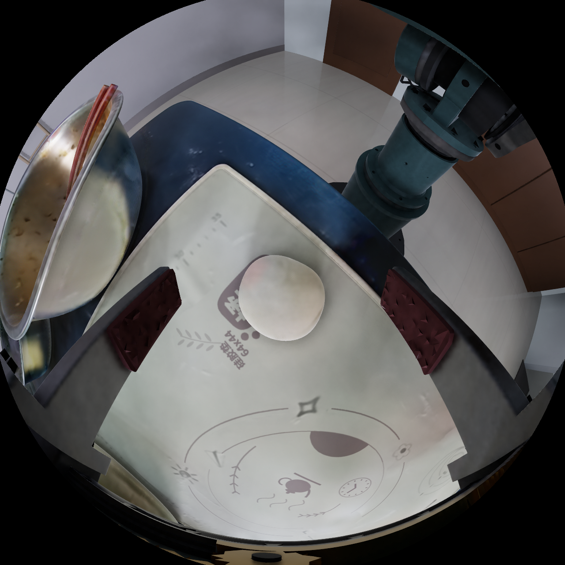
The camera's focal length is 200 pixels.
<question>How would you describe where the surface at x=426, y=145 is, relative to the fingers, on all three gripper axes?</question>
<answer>21.4 centimetres right; 12.8 centimetres up; 20.5 centimetres forward.</answer>
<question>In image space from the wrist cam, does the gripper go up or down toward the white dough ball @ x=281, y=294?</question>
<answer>Down.</answer>
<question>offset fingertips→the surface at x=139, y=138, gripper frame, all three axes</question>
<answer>22.0 centimetres left; 14.2 centimetres up; 20.7 centimetres forward.</answer>
